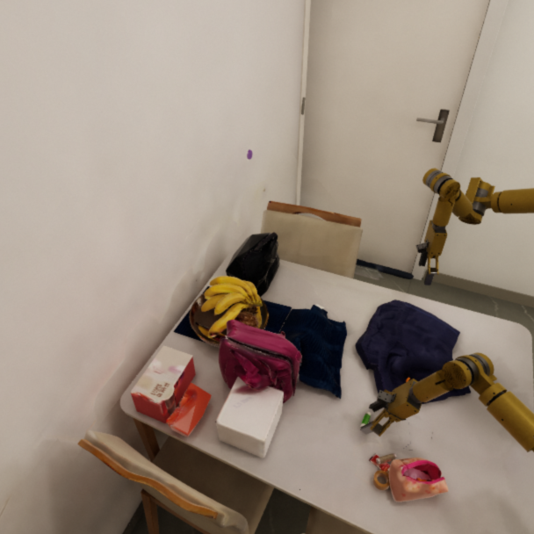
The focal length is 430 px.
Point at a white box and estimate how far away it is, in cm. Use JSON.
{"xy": [254, 417], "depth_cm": 121.1}
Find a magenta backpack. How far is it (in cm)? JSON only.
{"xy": [256, 367], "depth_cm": 128.5}
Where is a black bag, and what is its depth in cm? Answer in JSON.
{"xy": [258, 252], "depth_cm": 168.2}
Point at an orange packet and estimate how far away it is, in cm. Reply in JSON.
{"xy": [177, 422], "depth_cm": 127.2}
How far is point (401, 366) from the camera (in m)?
1.399
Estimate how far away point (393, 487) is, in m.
1.116
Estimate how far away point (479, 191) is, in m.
1.534
